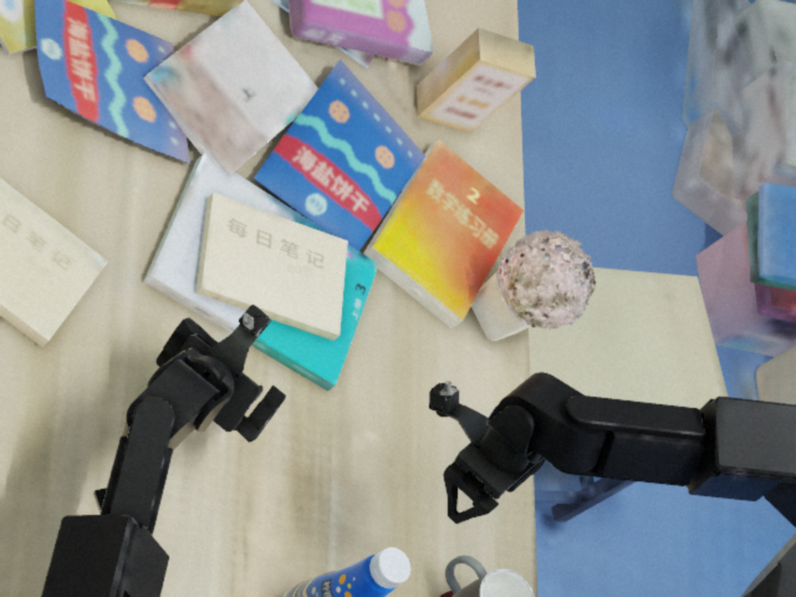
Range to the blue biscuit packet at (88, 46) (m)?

2.59 metres

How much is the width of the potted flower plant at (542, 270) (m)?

0.16 metres

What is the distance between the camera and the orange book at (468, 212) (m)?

2.81 metres

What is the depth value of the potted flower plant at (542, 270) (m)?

2.66 metres

